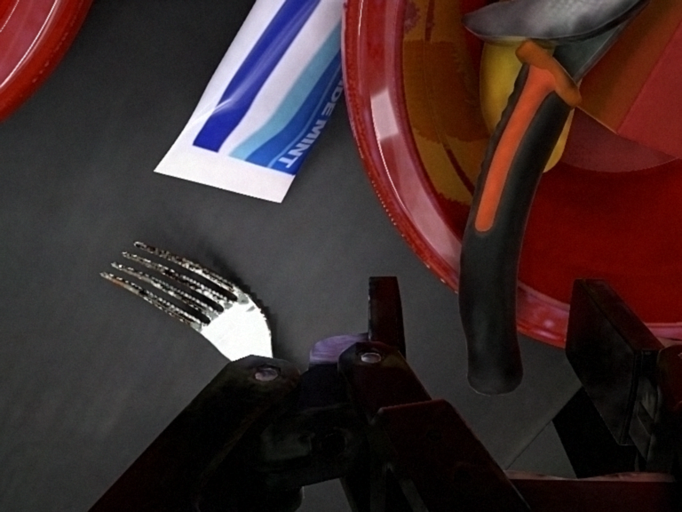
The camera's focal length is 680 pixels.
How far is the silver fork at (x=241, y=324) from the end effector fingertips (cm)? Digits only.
10.9
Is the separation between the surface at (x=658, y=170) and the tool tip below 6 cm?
nope
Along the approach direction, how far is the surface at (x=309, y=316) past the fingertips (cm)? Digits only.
7.2
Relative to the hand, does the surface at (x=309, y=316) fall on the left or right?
left
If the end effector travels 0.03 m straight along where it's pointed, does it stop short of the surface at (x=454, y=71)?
yep
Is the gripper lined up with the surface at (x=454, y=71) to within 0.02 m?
nope
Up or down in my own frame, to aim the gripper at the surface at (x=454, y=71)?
up
